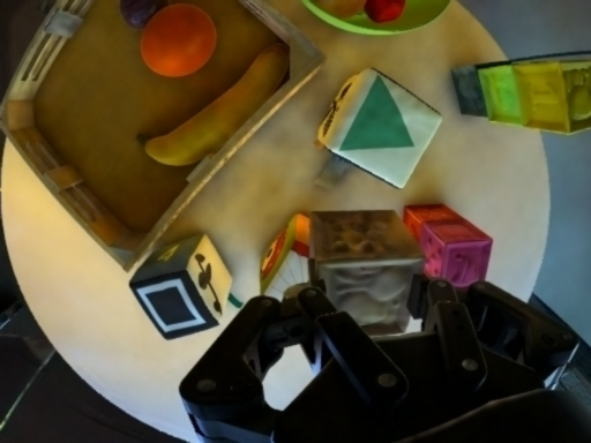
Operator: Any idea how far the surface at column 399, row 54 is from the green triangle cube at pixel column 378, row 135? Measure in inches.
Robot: ~5.1 in
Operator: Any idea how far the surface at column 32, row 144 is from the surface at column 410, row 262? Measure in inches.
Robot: ~16.4 in
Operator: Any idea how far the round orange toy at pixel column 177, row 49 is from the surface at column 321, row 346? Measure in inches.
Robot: ~9.6 in
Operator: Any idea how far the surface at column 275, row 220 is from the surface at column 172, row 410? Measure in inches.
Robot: ~17.7 in
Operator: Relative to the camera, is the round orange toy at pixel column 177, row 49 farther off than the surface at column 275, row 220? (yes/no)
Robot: No
